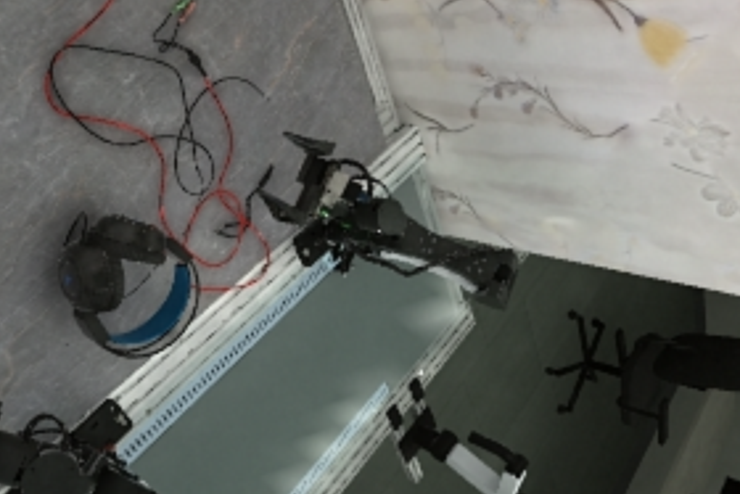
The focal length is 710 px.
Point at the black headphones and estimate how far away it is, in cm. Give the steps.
Location: (85, 289)
Edges: (97, 342), (155, 226)
Apparent size = √((155 - 97)² + (342 - 226)²) = 130 px
Real size ≈ 18.2 cm
Depth = focal length × real size / apparent size = 710 × 18.2 / 130 = 99.4 cm
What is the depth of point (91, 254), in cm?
94.9
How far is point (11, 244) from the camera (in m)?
0.954
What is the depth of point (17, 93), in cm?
92.9
